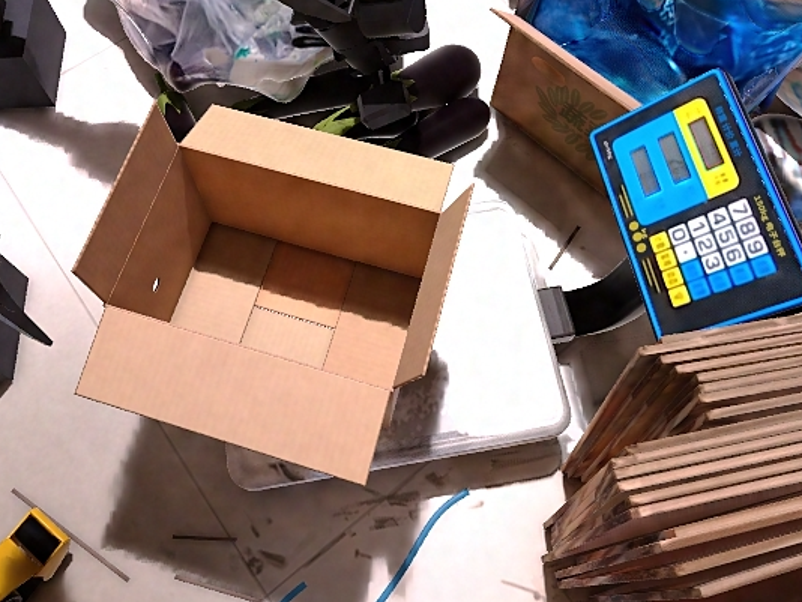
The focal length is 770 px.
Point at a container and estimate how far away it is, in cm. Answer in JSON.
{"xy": [702, 12], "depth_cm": 95.4}
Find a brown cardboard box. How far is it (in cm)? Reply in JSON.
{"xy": [371, 213], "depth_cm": 82.6}
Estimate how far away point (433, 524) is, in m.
0.917
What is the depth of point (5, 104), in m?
1.177
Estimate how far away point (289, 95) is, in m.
1.092
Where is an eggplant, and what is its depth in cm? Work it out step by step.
Location: (457, 72)
Opposite edges: (427, 54), (453, 101)
Size in pixels = √((453 − 427)² + (101 − 54)²) = 54 px
Actual size ≈ 7.7 cm
Depth = focal length × actual size / size in pixels = 770 × 7.7 / 54 = 109.8 cm
